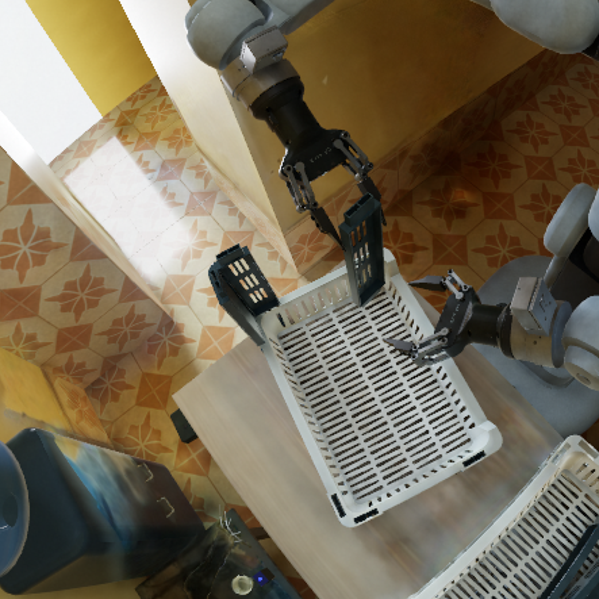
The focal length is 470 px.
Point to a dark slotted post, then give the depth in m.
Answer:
(369, 204), 0.505 m

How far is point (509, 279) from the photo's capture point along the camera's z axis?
4.571 feet

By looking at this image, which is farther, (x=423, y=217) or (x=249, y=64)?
(x=423, y=217)

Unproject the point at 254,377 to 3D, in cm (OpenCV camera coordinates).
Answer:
(-8.6, 15.2, 90.9)

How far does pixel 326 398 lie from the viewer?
2.810ft

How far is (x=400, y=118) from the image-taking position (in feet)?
4.926

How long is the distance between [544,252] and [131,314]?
1590 millimetres

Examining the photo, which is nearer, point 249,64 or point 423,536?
point 249,64

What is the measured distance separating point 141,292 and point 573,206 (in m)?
1.386

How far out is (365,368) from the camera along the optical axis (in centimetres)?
86.6

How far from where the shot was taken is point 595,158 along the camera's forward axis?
5.926ft

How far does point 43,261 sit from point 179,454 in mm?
831

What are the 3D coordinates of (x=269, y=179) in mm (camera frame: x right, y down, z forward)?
(-85, -346, 1334)

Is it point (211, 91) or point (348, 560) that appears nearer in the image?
point (348, 560)

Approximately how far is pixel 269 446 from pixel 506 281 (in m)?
0.946

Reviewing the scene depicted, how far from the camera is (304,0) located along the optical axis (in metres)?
0.503

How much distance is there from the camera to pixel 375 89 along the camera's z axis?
1319 millimetres

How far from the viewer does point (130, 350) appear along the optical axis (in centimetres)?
182.1
